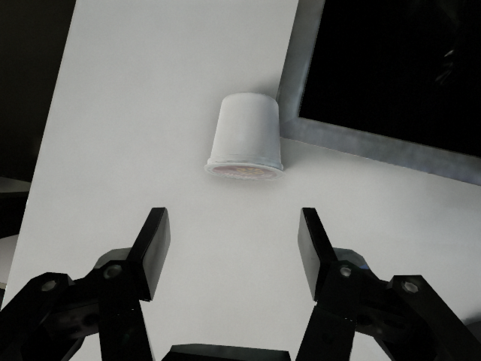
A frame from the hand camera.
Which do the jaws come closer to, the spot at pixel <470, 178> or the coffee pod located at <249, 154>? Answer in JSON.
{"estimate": "coffee pod located at <249, 154>"}

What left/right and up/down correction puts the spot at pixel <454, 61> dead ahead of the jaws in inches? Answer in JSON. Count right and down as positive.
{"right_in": 9.6, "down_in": -2.2}

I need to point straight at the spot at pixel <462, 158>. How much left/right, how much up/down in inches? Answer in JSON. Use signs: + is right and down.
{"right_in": 6.3, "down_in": -0.2}

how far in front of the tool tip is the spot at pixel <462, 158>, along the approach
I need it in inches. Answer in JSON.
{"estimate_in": 2.5}

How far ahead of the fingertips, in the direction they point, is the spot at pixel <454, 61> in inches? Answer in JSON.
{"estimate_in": 8.8}

